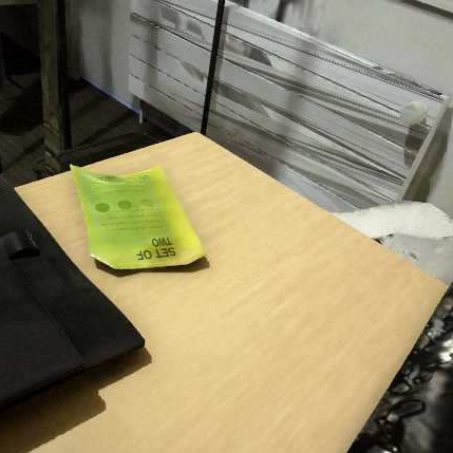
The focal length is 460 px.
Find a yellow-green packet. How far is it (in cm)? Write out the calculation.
Location: (128, 224)
Edges: (86, 224), (180, 202)
Size in the image = sqrt((180 - 86)^2 + (224 - 202)^2) = 97 px
True size ≈ 5.9 cm
Distance = focal length * true size / size in the image = 460 * 5.9 / 97 = 28.0 cm
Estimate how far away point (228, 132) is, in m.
1.638
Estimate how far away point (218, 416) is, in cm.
19.3
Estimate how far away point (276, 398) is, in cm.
20.4
